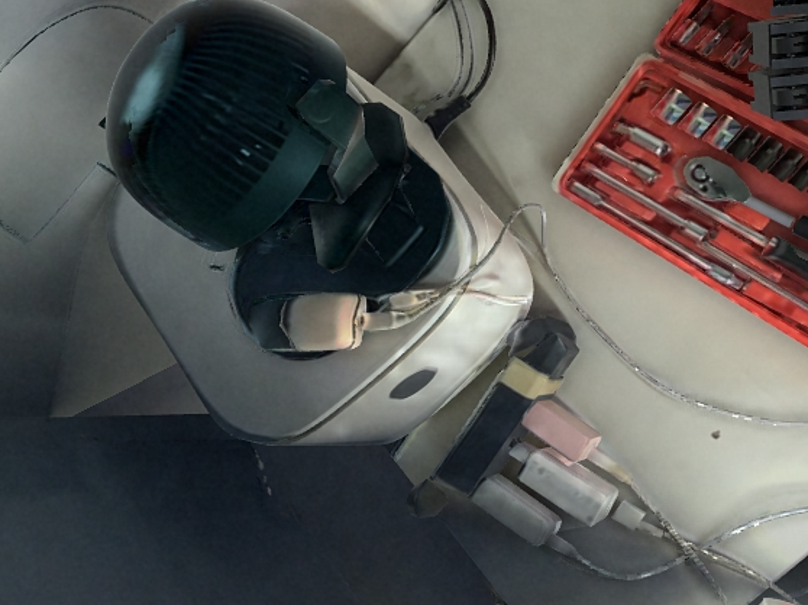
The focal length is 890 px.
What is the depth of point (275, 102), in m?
0.449
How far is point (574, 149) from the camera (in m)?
0.701
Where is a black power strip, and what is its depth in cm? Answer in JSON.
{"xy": [466, 458], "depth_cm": 67.4}
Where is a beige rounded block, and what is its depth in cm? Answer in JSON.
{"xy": [339, 314], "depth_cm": 56.6}
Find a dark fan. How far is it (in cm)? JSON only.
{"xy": [210, 164], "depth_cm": 44.8}
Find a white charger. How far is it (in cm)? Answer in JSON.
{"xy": [574, 479], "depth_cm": 63.6}
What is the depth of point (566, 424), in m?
0.648
